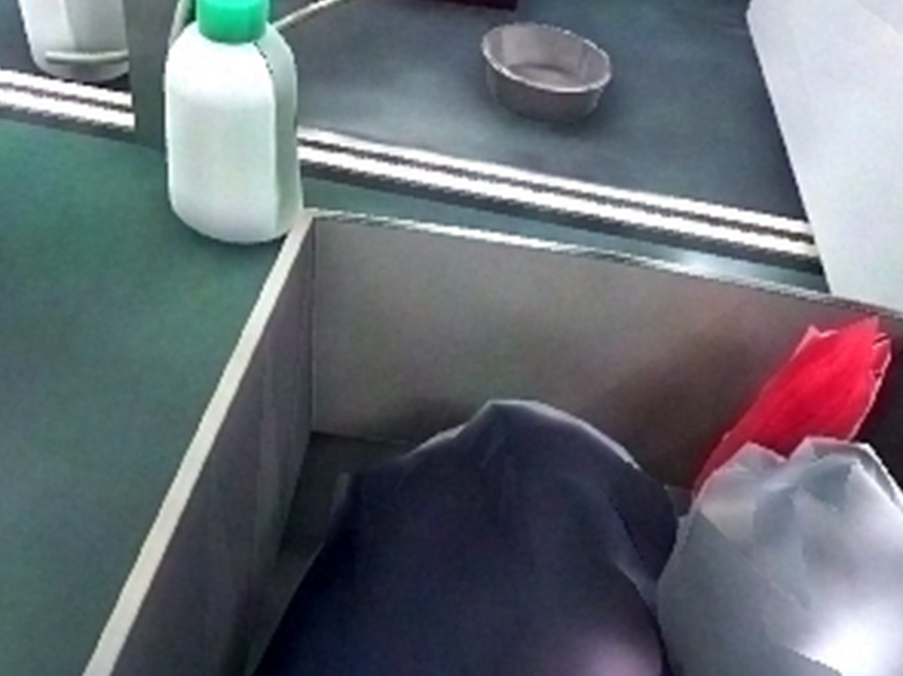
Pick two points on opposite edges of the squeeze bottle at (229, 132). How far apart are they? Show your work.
True size: about 5.6 cm
Endpoints: (166, 135), (296, 129)
Size in the image = sqrt((296 - 166)^2 + (135 - 129)^2) = 130 px
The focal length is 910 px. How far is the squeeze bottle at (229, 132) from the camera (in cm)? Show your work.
Distance from the camera = focal length * true size / size in the image = 910 * 5.6 / 130 = 39.2 cm
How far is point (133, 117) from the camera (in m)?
0.477
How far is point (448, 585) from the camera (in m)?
0.218
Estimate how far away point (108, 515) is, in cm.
31.5
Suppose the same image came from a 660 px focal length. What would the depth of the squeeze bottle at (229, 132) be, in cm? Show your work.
Distance from the camera = focal length * true size / size in the image = 660 * 5.6 / 130 = 28.4 cm
